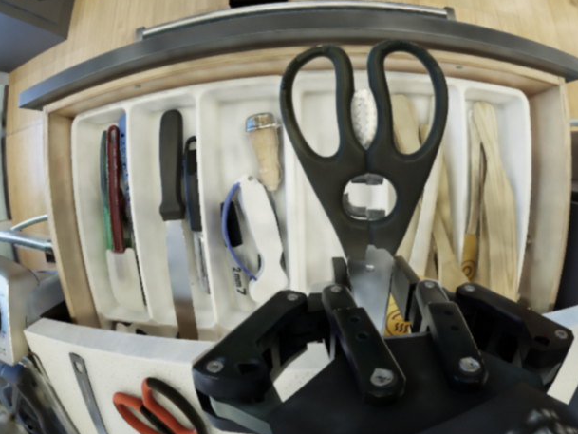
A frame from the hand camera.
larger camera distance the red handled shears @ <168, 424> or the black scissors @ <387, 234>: the red handled shears
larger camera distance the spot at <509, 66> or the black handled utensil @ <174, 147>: the black handled utensil @ <174, 147>
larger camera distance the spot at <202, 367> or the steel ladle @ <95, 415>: the steel ladle @ <95, 415>
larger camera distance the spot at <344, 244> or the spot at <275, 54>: the spot at <275, 54>
